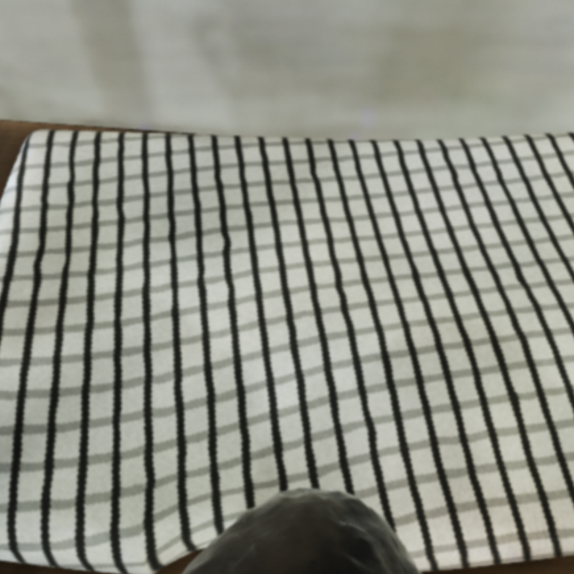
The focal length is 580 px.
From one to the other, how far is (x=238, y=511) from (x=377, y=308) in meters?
0.077

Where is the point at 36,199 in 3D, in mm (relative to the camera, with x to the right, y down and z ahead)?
(-97, -34, 225)

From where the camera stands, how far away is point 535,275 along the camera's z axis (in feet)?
0.699

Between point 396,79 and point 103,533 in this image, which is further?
point 396,79

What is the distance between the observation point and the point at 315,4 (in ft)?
0.971

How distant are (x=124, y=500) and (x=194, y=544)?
0.078 ft

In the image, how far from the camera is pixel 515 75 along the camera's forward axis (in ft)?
1.061

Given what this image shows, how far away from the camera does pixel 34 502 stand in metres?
0.175

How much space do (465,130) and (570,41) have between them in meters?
0.083

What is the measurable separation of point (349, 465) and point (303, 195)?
0.101m

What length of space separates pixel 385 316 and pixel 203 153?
10.0 centimetres

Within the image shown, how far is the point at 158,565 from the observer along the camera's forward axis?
180 mm

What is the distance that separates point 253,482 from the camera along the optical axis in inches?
7.15

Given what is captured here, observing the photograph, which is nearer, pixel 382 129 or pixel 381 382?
pixel 381 382

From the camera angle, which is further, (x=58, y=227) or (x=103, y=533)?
(x=58, y=227)

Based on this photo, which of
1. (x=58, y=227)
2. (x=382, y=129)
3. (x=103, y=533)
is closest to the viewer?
(x=103, y=533)

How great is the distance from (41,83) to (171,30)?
0.105 meters

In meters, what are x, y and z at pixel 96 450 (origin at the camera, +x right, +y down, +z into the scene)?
(-0.056, 0.047, 0.182)

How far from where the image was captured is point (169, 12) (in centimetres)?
31.0

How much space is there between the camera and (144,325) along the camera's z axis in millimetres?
199

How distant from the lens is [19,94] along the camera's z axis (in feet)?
1.240

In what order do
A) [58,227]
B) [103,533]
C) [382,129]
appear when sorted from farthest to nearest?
[382,129] → [58,227] → [103,533]

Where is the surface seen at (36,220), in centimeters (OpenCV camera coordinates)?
(-9.4, -2.6, 22.0)
